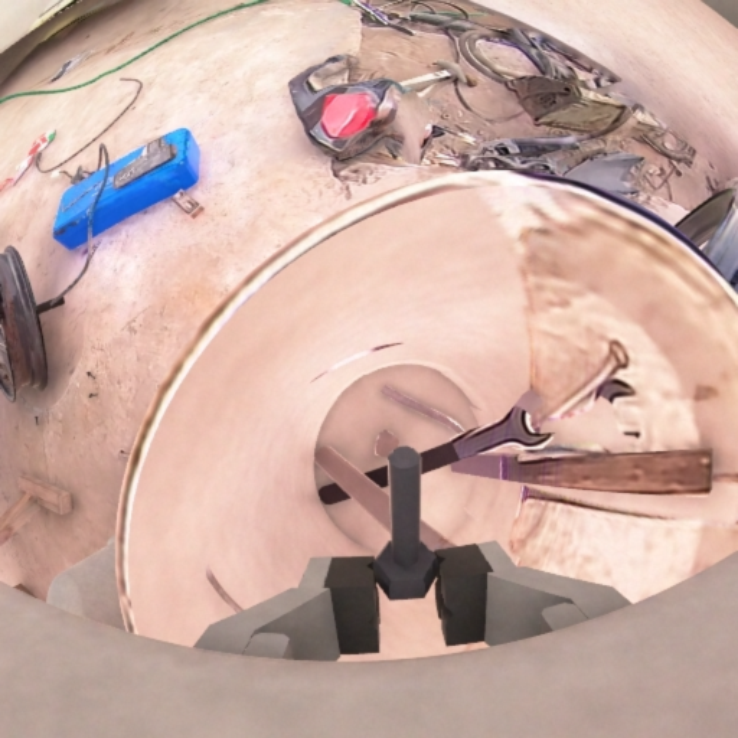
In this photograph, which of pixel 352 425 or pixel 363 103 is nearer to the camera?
pixel 352 425

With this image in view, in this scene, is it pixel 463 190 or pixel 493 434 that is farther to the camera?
pixel 493 434

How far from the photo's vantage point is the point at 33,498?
0.427m

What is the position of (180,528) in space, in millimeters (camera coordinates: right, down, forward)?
(-83, 71, 138)

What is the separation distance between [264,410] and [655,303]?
0.715 ft

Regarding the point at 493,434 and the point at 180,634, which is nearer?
the point at 180,634

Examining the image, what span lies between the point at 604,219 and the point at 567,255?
1.26 inches

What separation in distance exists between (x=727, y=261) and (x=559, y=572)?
29.1 cm

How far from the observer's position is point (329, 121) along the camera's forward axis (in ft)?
1.707

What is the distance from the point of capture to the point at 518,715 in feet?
0.059

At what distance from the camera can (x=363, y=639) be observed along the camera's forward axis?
2.34 inches

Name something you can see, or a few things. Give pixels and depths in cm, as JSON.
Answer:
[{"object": "wrapper", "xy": [38, 143], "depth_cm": 58.3}, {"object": "black tail light fairing", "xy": [358, 116], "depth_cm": 52.8}, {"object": "open end wrench", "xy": [441, 456], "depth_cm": 33.5}, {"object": "dark grey bolt", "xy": [399, 561], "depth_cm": 6.8}]

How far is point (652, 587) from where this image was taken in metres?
0.152

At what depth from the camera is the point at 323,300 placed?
0.491 feet

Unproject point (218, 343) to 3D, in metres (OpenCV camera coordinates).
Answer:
(-0.047, -0.008, 0.108)

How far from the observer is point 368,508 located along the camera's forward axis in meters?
0.320

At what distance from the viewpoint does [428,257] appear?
0.152 m

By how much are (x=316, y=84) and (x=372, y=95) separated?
139 mm
